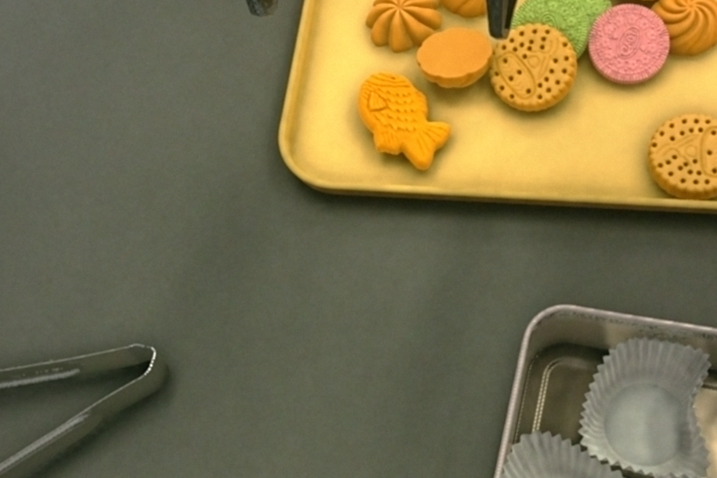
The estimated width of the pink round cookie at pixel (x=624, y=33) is 4.5 centimeters.
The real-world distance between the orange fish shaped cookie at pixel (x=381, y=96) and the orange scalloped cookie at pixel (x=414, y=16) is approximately 5.9 centimeters.
